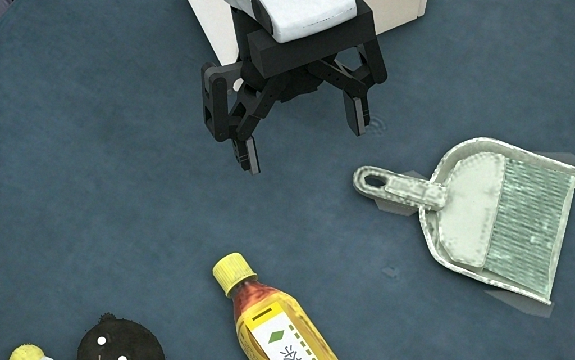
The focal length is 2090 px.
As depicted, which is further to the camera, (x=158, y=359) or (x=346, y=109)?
(x=158, y=359)

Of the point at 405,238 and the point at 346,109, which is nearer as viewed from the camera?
the point at 346,109

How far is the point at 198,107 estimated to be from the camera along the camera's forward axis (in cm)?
195.9

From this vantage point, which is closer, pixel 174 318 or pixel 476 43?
pixel 174 318

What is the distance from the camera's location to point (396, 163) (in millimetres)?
1940

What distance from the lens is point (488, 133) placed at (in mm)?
1959

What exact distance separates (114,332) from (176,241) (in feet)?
0.467

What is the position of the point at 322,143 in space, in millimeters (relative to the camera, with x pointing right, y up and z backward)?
(33, 34, -1947)

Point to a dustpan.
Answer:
(471, 227)

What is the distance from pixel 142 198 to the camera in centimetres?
191.4

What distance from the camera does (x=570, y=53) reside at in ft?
6.569

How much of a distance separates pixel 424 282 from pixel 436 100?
0.189 m

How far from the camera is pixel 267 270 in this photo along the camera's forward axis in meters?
1.886

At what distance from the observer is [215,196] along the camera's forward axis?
1.917m

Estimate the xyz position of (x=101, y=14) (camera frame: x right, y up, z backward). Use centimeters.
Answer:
(-17.8, 15.8, -200.1)

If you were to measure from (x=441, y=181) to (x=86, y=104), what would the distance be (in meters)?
0.340

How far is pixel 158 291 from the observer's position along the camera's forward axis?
187.2 cm

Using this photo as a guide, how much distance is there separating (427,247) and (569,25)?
28.0 centimetres
